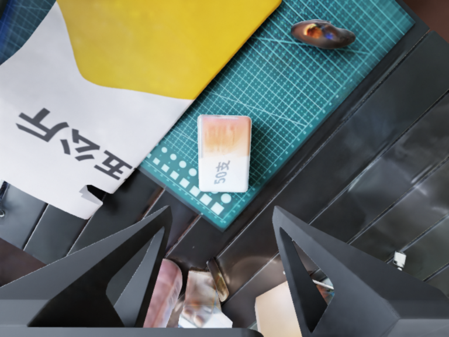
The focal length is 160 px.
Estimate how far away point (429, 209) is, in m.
0.19
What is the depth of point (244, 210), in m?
0.20
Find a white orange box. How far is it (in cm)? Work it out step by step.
Location: (225, 171)
Edges: (224, 115), (224, 191)
Span in the image = 191 − 115 = 76 px
True span ≈ 7.7 cm
Depth = focal length × true span ÷ span in the image = 160 × 7.7 ÷ 76 = 16.2 cm
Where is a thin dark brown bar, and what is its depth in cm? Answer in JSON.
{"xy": [211, 265], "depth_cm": 21.2}
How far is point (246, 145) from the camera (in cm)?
15.3
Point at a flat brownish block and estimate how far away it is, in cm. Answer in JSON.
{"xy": [200, 282], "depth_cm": 22.3}
